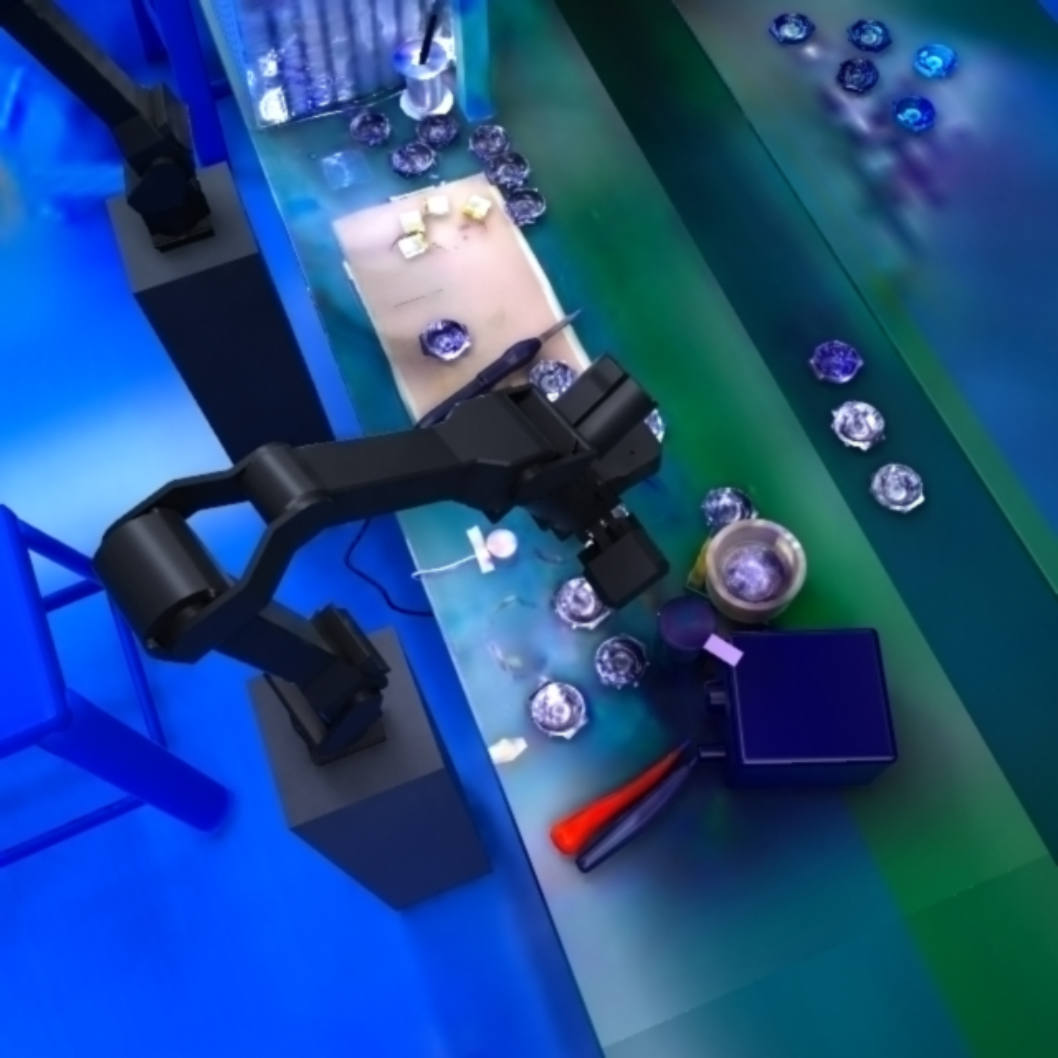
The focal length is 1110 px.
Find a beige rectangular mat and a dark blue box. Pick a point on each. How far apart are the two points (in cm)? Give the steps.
Beige rectangular mat: at (505, 276), depth ≈ 116.6 cm
Dark blue box: at (766, 711), depth ≈ 86.7 cm
Offset in the image plane ≈ 45.8 cm
Depth offset = 116.6 − 86.7 = 29.9 cm
Straight-line distance = √(offset in the image plane² + depth offset²) = √(45.8² + 29.9²) = 54.7 cm
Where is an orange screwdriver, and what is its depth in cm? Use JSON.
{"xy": [577, 827], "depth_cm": 90.0}
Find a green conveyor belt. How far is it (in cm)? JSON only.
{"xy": [779, 305], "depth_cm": 114.3}
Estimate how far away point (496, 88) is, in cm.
128.3
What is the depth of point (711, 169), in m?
1.223
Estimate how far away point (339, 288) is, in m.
1.170
